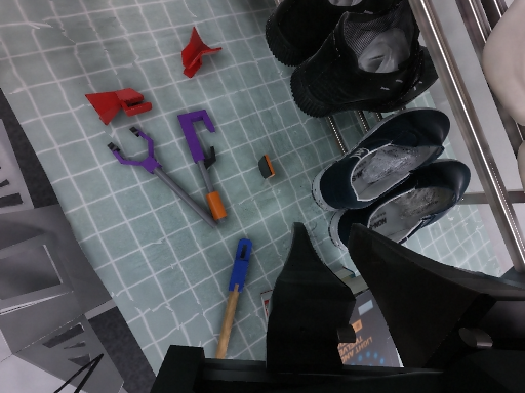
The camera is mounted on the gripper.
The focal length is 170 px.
Query: How far is the black shoe at (384, 62) laterally from where the fingertips are, in m?
Result: right 0.116 m
Query: Give me the in-plane correction for aiming the gripper at the metal shoe rack at (493, 193). I need it in m.
Result: right 0.155 m and up 0.016 m
Query: Does the end effector need a leftward or rightward shift to align with the purple hooked stick at (211, 198)?
Result: left
Query: Estimate the straight-line distance from the gripper tips to the shoehorn handle at (224, 337). I need it in m.
Result: 0.275 m
Query: Would a 0.36 m advance of the TCP along its approach vector fall short of the orange black block at (268, 169)? True or false?
Result: false
Query: How big is the sideways gap from the hand to the heel guide at (196, 46), and which way, in m?
Result: left 0.164 m
